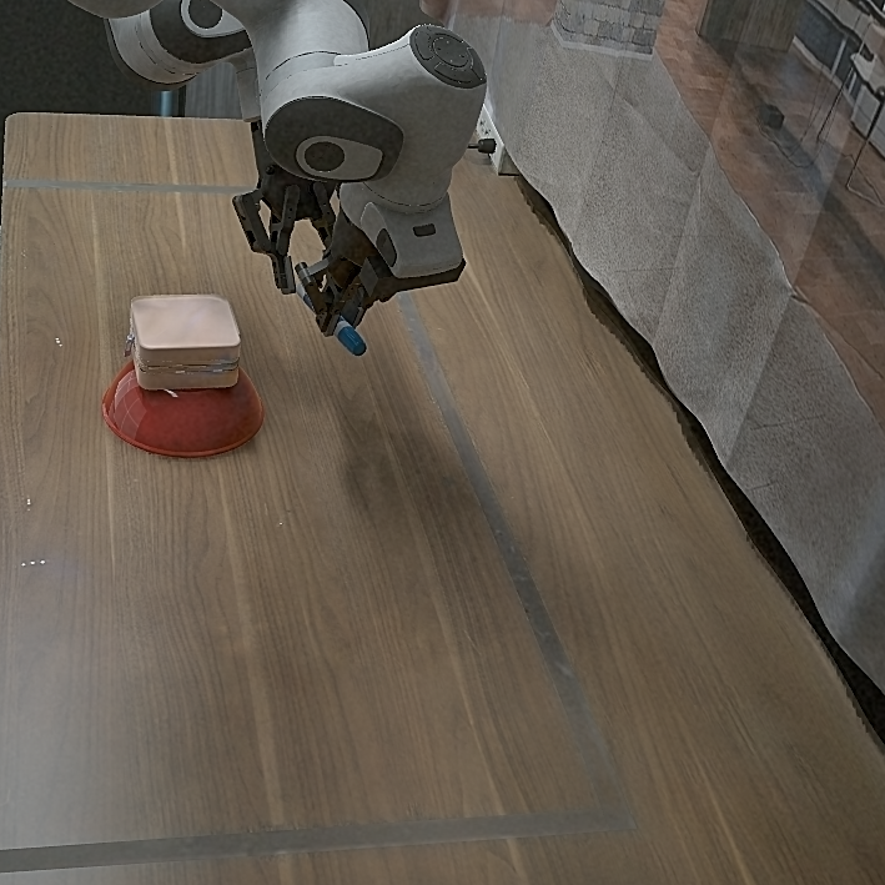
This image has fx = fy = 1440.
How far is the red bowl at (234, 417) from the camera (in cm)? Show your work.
True size ≈ 16.3 cm
Edge pixels: (102, 405), (264, 414)
Size in pixels = √((264 − 102)² + (414 − 405)²) = 162 px
Distance = focal length × true size / size in pixels = 1440 × 16.3 / 162 = 144.9 cm
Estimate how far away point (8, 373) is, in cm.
149.8
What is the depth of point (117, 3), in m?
1.023
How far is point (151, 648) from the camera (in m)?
1.203
